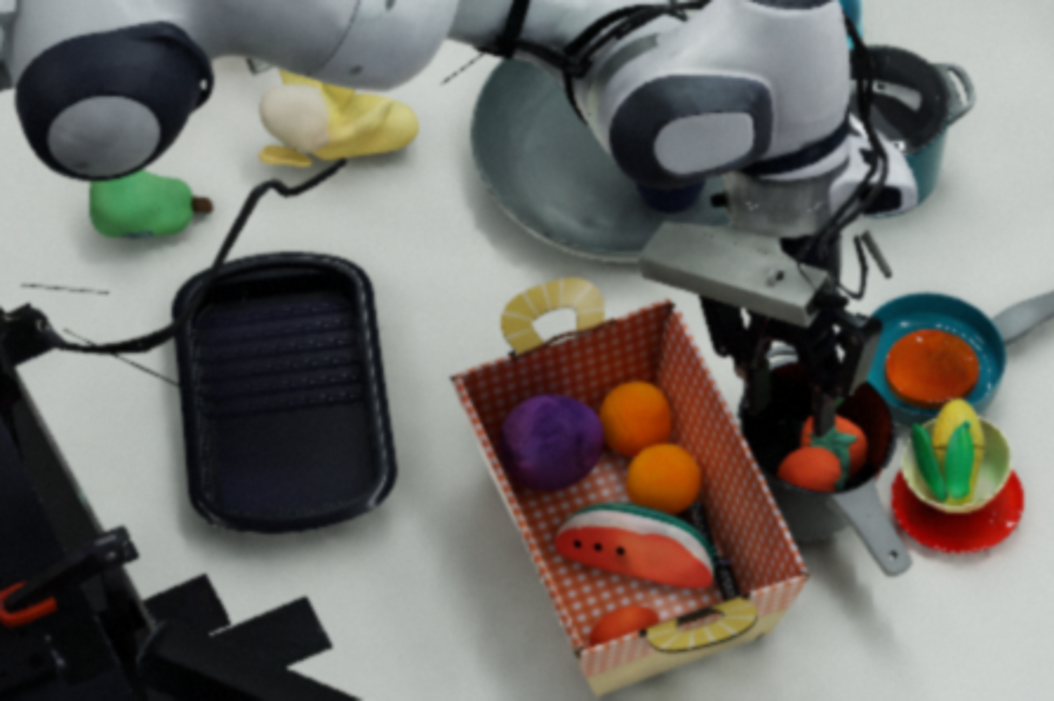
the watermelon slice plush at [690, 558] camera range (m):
2.83
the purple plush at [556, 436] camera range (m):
2.84
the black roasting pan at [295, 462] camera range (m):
2.92
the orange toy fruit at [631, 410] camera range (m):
2.89
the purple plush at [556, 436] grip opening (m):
0.08
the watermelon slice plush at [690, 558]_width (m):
0.05
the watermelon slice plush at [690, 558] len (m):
0.11
